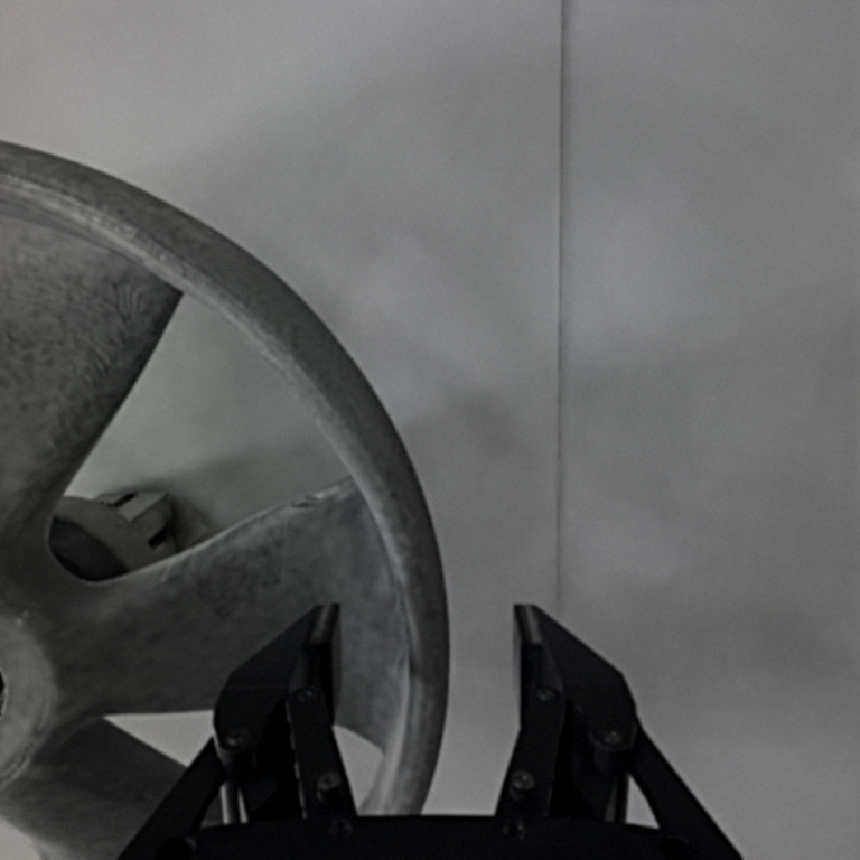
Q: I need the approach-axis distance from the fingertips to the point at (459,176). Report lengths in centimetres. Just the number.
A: 11.4
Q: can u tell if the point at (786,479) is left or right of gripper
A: right
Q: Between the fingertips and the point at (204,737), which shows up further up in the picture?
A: the fingertips
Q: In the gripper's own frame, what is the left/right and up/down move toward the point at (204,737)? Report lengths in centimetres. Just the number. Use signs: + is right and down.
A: [-11.8, 12.8]
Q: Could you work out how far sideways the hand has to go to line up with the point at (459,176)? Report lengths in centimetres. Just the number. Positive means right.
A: 1.3
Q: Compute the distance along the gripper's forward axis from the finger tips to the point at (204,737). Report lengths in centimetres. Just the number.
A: 11.5
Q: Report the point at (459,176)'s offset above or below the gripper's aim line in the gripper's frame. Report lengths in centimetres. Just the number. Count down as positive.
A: -14.8
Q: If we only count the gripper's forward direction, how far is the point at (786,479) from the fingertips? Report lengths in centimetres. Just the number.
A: 11.8
